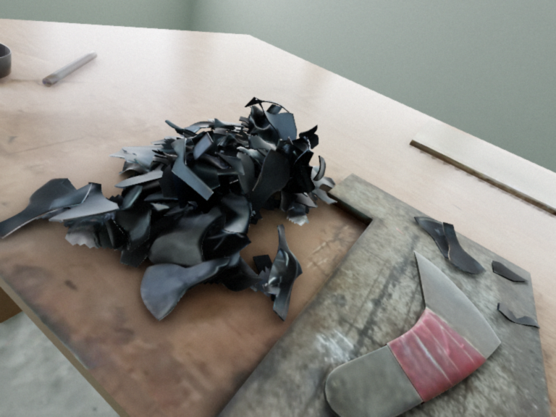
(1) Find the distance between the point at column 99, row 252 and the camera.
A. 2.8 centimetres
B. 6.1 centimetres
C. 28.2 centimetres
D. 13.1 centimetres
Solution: C. 28.2 centimetres
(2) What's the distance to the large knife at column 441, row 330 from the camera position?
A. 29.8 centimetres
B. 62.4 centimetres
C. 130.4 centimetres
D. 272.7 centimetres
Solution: A. 29.8 centimetres
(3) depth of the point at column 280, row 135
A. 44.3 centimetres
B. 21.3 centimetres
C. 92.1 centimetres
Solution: A. 44.3 centimetres
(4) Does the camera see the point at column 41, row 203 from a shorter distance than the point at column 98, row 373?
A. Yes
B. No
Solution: B. No
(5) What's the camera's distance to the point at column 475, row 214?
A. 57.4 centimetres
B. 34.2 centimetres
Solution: A. 57.4 centimetres
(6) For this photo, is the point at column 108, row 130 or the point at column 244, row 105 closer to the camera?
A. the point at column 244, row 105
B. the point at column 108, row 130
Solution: B. the point at column 108, row 130
